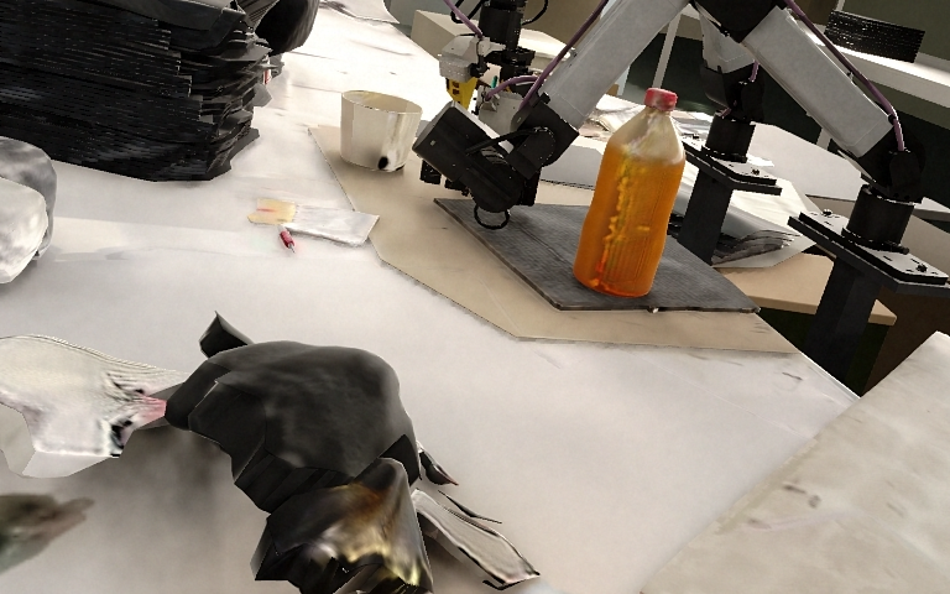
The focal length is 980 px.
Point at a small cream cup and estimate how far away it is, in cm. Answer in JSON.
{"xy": [391, 130], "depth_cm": 130.2}
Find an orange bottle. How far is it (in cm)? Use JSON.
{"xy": [633, 223], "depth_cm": 102.1}
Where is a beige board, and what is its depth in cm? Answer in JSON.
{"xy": [405, 225], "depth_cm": 114.5}
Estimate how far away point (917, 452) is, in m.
0.870
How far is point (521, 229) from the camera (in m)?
1.208
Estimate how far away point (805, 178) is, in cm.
278.0
